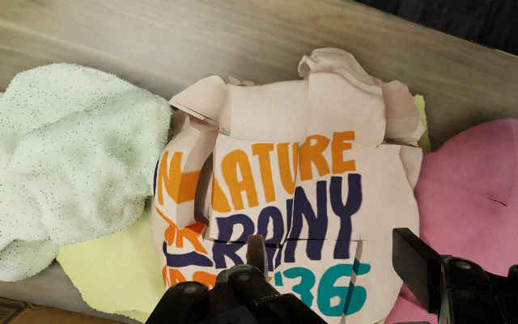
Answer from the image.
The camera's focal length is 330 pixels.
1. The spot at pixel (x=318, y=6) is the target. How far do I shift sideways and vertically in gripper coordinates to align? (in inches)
right 0.8 inches; up 6.0 inches
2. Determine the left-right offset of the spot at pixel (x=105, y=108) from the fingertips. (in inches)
left 5.4 inches
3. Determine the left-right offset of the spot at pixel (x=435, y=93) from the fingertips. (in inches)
right 5.1 inches
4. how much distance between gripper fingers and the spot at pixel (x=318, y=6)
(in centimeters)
21.8 centimeters
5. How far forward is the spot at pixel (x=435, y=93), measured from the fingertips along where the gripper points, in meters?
0.154 meters
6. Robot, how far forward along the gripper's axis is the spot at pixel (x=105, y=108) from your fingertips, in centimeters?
7.4 centimeters
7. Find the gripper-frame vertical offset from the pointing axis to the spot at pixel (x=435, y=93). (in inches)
up 3.0 inches
